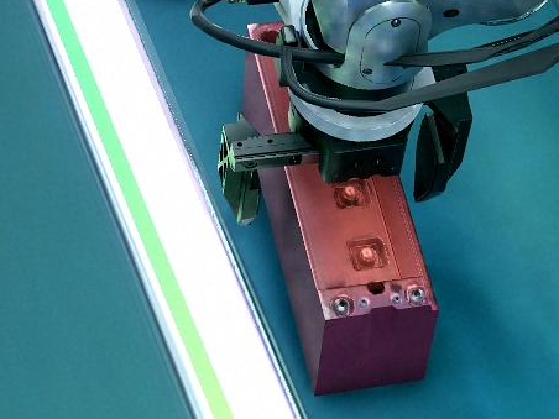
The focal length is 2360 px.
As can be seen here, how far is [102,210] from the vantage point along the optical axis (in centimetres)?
117.9

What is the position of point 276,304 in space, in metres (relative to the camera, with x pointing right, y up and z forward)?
(-0.002, -0.047, 1.151)

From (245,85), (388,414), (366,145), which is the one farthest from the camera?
(245,85)

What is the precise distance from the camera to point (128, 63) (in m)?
1.232

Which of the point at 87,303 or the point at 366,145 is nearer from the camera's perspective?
the point at 366,145

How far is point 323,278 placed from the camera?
3.547 ft

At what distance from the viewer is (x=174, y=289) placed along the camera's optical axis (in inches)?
45.47

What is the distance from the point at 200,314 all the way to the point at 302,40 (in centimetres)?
18.6

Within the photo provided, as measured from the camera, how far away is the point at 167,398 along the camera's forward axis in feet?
3.672

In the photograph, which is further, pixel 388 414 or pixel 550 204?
pixel 550 204

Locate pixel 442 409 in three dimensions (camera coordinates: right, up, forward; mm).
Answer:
(78, -96, 1123)

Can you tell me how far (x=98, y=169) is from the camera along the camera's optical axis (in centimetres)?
119.4

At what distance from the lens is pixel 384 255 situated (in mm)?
1092

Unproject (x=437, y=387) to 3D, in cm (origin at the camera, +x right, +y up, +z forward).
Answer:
(7.6, -8.5, 113.0)

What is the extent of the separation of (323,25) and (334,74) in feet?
0.113

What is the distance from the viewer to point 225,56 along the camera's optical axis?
4.065ft

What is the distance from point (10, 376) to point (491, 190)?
264 millimetres

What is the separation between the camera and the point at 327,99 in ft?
3.210

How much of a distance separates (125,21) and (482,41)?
19.0cm

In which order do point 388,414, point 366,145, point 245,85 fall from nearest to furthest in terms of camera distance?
point 366,145 → point 388,414 → point 245,85

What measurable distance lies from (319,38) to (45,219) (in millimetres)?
216

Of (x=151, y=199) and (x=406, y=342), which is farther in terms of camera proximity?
(x=151, y=199)

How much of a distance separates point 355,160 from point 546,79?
22.5cm
